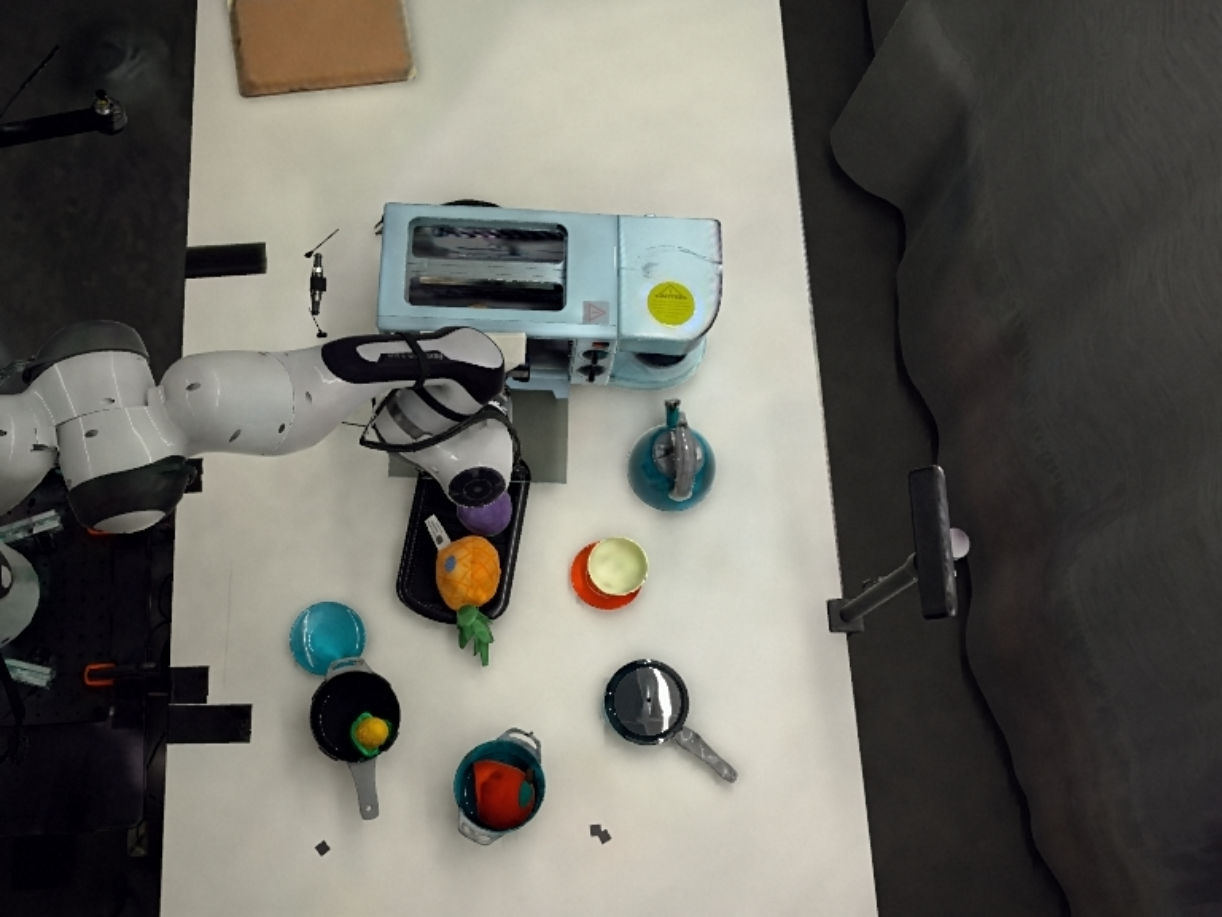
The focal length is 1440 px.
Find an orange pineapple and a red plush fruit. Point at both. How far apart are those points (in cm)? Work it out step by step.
Orange pineapple: at (460, 569), depth ≈ 188.5 cm
Red plush fruit: at (511, 788), depth ≈ 180.9 cm
Gap in the image plane ≈ 27.9 cm
Depth gap = 188.5 - 180.9 = 7.6 cm
Distance = √(gap in the image plane² + depth gap²) = √(27.9² + 7.6²) = 28.9 cm
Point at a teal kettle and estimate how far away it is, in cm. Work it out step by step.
Location: (697, 489)
Edges: (646, 503), (697, 431)
Apparent size = √((697 - 646)² + (503 - 431)²) = 88 px
Actual size ≈ 12.4 cm
Depth = focal length · actual size / apparent size = 1440 · 12.4 / 88 = 202.9 cm
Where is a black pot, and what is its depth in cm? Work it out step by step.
Location: (361, 696)
Edges: (310, 725), (391, 745)
Apparent size = √((391 - 310)² + (745 - 725)²) = 83 px
Actual size ≈ 10.7 cm
Depth = focal length · actual size / apparent size = 1440 · 10.7 / 83 = 185.6 cm
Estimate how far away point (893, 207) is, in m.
3.09
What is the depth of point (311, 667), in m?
1.90
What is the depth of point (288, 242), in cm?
210.3
